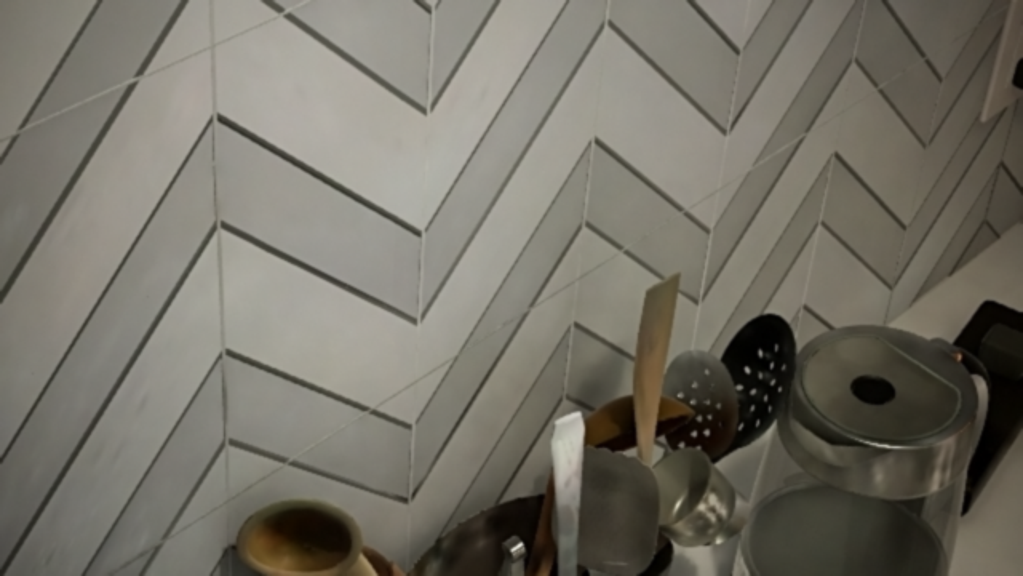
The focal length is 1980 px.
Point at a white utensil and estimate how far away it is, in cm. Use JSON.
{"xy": [568, 490], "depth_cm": 123.2}
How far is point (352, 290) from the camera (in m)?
1.11
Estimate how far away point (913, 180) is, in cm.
164.0
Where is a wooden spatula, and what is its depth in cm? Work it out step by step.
Location: (664, 311)
Endpoints: (637, 444), (663, 280)
Size in the image = √((663 − 637)² + (444 − 280)²) = 166 px
Actual size ≈ 10.9 cm
Distance = focal length × actual size / size in the image = 1980 × 10.9 / 166 = 130.0 cm
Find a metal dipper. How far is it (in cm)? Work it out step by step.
Location: (692, 474)
Endpoints: (690, 446), (701, 545)
Size in the image = √((701 − 690)² + (545 − 446)²) = 100 px
Actual size ≈ 6.6 cm
Distance = focal length × actual size / size in the image = 1980 × 6.6 / 100 = 130.7 cm
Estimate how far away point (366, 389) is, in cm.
117.1
